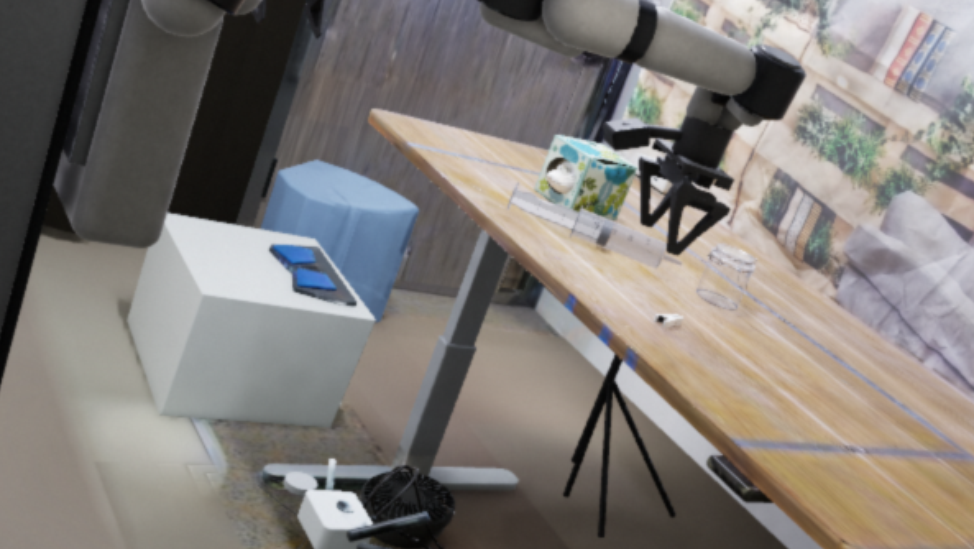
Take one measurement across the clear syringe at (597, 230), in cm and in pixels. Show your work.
Real size: about 29.6 cm
Edge pixels: (512, 193), (670, 262)
Apparent size = sqrt((670 - 512)^2 + (262 - 193)^2) = 172 px
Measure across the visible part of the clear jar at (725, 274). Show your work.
Real size: about 10.6 cm
Edge pixels: (713, 305), (737, 248)
Apparent size = sqrt((737 - 713)^2 + (305 - 248)^2) = 62 px
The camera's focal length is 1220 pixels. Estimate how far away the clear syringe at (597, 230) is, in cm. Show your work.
Distance = focal length * real size / apparent size = 1220 * 29.6 / 172 = 210.0 cm
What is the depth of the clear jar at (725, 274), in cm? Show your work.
Distance = focal length * real size / apparent size = 1220 * 10.6 / 62 = 208.6 cm
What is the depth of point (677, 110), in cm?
282.7
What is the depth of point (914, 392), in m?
1.997
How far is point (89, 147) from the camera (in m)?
1.281
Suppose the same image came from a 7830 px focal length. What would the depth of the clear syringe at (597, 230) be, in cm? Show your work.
Distance = focal length * real size / apparent size = 7830 * 29.6 / 172 = 1347.5 cm
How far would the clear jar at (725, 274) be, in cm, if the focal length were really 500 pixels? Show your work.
Distance = focal length * real size / apparent size = 500 * 10.6 / 62 = 85.5 cm
